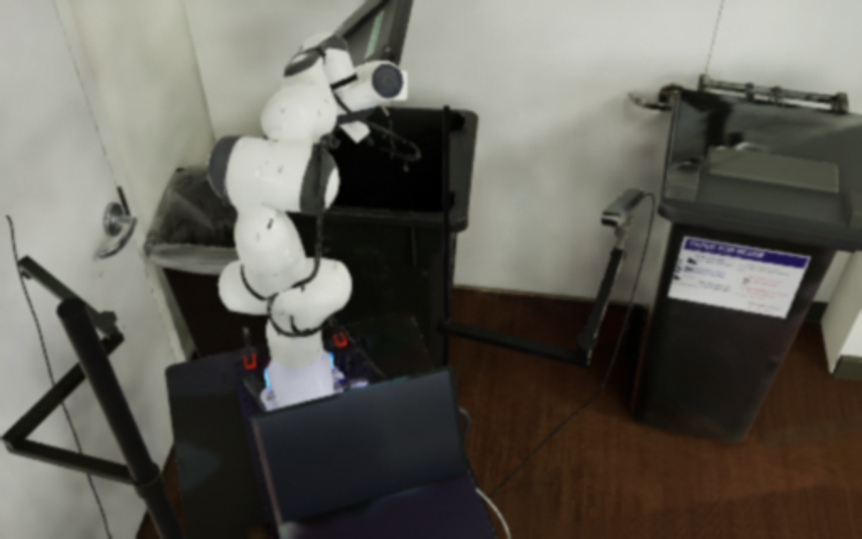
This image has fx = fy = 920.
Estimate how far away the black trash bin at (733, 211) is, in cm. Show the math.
Real size: about 40.6 cm
Edges: (660, 251), (826, 273)
Apparent size = sqrt((826 - 660)^2 + (273 - 251)^2) = 167 px
Distance from the camera = focal length * real size / apparent size = 920 * 40.6 / 167 = 223.7 cm
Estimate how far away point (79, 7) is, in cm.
211.9
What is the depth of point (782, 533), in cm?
269.8
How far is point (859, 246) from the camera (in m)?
2.123
